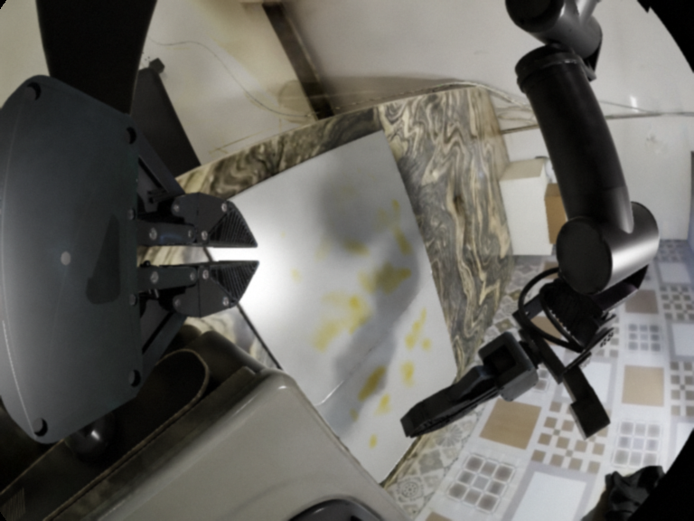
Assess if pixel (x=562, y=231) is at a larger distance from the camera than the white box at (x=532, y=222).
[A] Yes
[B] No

[B]

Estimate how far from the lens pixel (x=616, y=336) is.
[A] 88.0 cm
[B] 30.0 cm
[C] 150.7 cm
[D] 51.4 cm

[D]

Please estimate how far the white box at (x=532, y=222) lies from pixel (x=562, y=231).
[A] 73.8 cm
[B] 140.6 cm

[A]

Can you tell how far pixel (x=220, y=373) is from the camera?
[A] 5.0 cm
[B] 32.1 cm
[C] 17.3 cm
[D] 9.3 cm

[C]

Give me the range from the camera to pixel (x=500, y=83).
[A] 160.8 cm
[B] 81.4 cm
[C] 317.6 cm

[B]

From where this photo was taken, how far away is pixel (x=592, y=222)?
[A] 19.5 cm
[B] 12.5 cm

[A]

